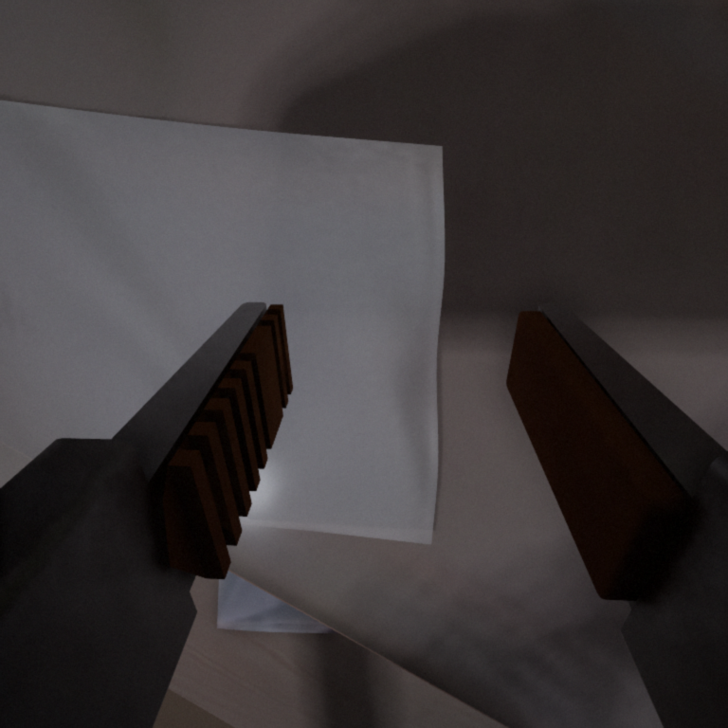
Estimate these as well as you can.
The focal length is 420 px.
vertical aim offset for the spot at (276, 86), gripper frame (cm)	up 3.9
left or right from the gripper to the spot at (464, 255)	right
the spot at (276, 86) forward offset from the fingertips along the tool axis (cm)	4.2
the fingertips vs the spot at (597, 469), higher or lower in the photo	higher
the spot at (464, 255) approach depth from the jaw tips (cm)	3.0
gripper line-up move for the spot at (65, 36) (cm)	left 7.2 / up 4.8
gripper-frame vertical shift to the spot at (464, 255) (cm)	up 0.7
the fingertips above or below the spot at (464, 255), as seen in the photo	below
